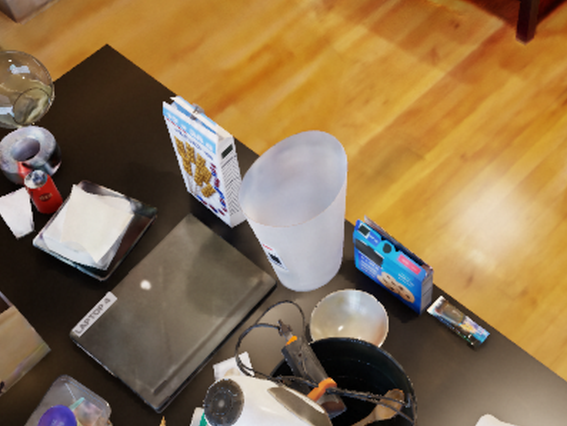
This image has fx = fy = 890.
Q1. I'm wondering how far the spot at (112, 193) is from the spot at (374, 133).
a: 2.8ft
b: 6.5ft
c: 4.3ft
d: 9.9ft
A1. c

Q2. Could you work out the distance between the blue snack box near (396, 262) and the translucent white bin near (296, 242)?
a: 0.7ft
b: 1.4ft
A2. a

Q3. What's the range from the camera to the blue snack box near (396, 262)?
a: 3.0ft
b: 6.1ft
A3. b

Q4. Can you tell how far the spot at (34, 93) is from the camera?
a: 0.7ft
b: 1.3ft
c: 4.8ft
d: 2.5ft
A4. c

